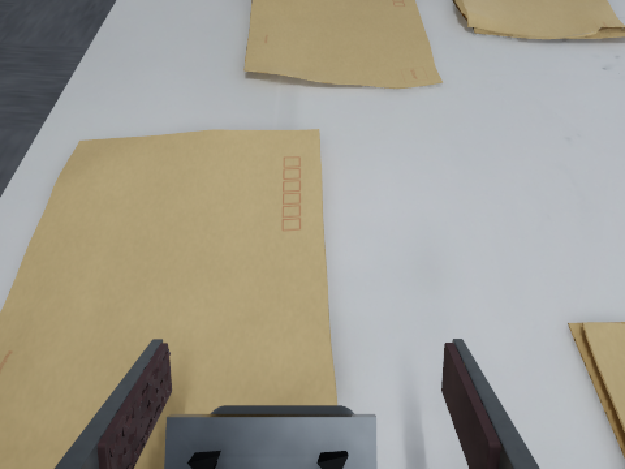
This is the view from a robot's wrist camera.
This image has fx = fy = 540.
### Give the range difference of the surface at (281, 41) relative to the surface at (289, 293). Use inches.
7.2 inches

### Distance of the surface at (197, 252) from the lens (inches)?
11.6 inches

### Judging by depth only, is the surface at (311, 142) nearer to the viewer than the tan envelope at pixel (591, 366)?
no

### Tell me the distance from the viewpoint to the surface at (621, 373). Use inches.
9.9 inches

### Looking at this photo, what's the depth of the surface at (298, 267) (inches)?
11.5 inches

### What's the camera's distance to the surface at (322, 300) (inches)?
10.9 inches

